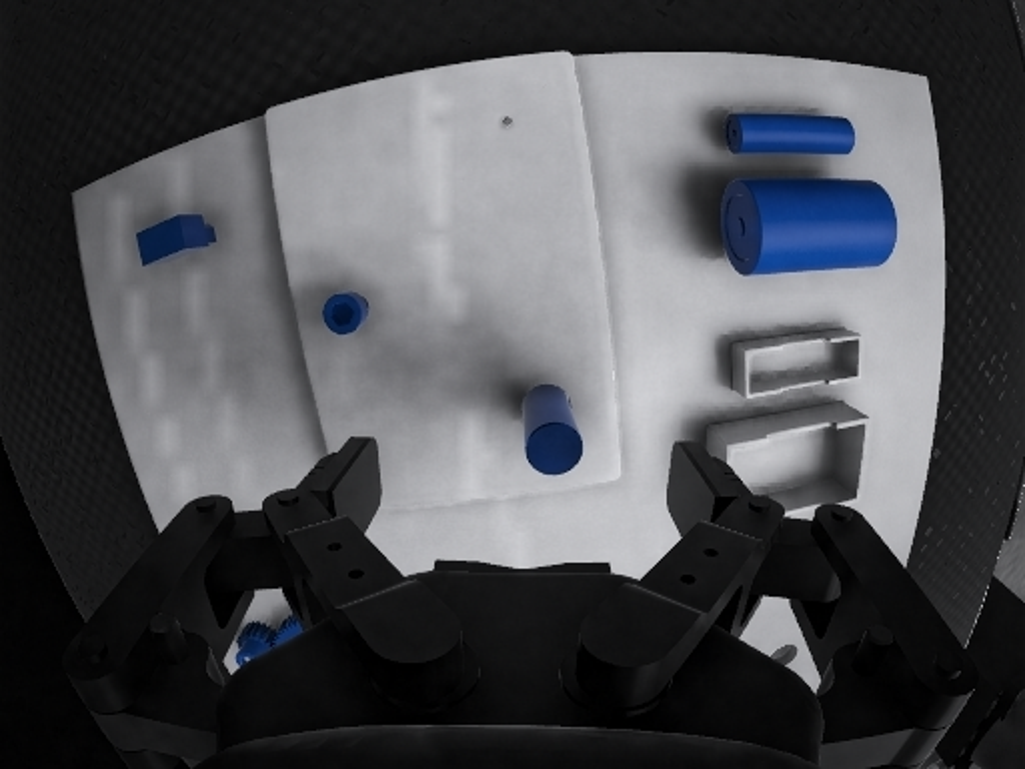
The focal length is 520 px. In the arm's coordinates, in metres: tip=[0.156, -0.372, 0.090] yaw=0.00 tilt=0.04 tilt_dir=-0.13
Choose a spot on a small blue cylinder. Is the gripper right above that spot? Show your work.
Small blue cylinder: at (341, 309)
Where the gripper would land: (522, 430)
Error right in the image: about -0.058 m
Error up in the image: about 0.043 m
Image right, in the arm's axes = (cos(yaw), sin(yaw)) = (cos(0.00), sin(0.00)) = (1.000, 0.000)
Image up, in the arm's axes = (-sin(yaw), cos(yaw)) = (0.000, 1.000)
Move = error right * image right + error up * image up = -0.058 * (1.000, 0.000) + 0.043 * (0.000, 1.000) = (-0.058, 0.043) m
Goal = tip + move = (0.156, -0.372) + (-0.058, 0.043) = (0.098, -0.329) m
Length of the move = sqrt((-0.058)^2 + 0.043^2) = 0.072 m
Lined up (within 0.02 m)? 0.072 >= 0.02, so no
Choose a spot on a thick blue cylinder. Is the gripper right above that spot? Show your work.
Thick blue cylinder: at (835, 233)
Where the gripper would land: (522, 430)
Error right in the image: about 0.100 m
Error up in the image: about 0.073 m
Image right, in the arm's axes = (cos(yaw), sin(yaw)) = (cos(0.00), sin(0.00)) = (1.000, 0.000)
Image up, in the arm's axes = (-sin(yaw), cos(yaw)) = (0.000, 1.000)
Move = error right * image right + error up * image up = 0.100 * (1.000, 0.000) + 0.073 * (0.000, 1.000) = (0.100, 0.073) m
Goal = tip + move = (0.156, -0.372) + (0.100, 0.073) = (0.256, -0.299) m
Length of the move = sqrt(0.100^2 + 0.073^2) = 0.124 m
Lined up (within 0.02 m)? 0.124 >= 0.02, so no
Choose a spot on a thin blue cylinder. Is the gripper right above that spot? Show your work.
Thin blue cylinder: at (789, 127)
Where the gripper would land: (522, 430)
Error right in the image: about 0.092 m
Error up in the image: about 0.110 m
Image right, in the arm's axes = (cos(yaw), sin(yaw)) = (cos(0.00), sin(0.00)) = (1.000, 0.000)
Image up, in the arm's axes = (-sin(yaw), cos(yaw)) = (0.000, 1.000)
Move = error right * image right + error up * image up = 0.092 * (1.000, 0.000) + 0.110 * (0.000, 1.000) = (0.092, 0.110) m
Goal = tip + move = (0.156, -0.372) + (0.092, 0.110) = (0.248, -0.262) m
Length of the move = sqrt(0.092^2 + 0.110^2) = 0.143 m
Lined up (within 0.02 m)? 0.143 >= 0.02, so no
